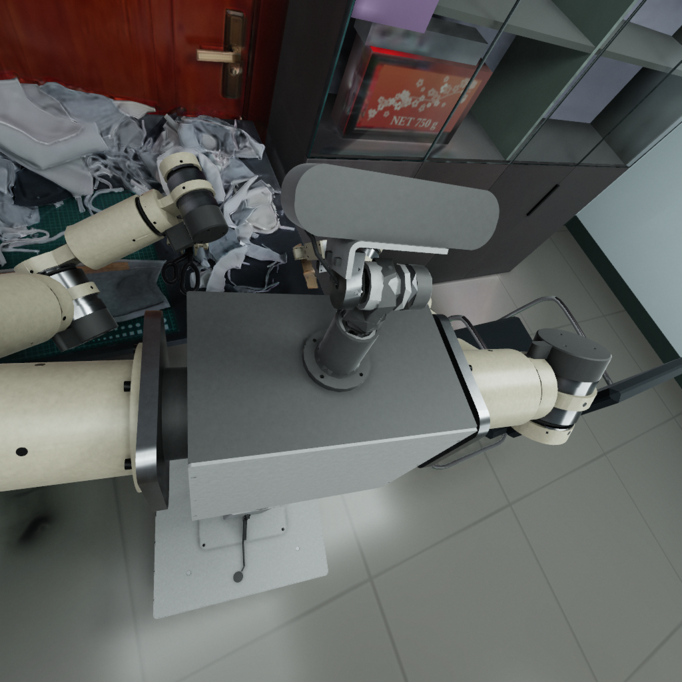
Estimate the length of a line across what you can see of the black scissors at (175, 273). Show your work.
Actual span ≈ 7.9 cm
Opposite edges: (161, 277), (197, 268)
Span in pixels = √((197 − 161)² + (277 − 268)²) = 37 px
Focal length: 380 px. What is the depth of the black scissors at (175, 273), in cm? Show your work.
Depth = focal length × actual span ÷ span in pixels = 380 × 7.9 ÷ 37 = 81.1 cm
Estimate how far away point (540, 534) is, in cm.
181.2
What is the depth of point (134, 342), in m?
0.848
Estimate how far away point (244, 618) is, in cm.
130.1
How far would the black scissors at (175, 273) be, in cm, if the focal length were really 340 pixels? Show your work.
Depth = focal length × actual span ÷ span in pixels = 340 × 7.9 ÷ 37 = 72.6 cm
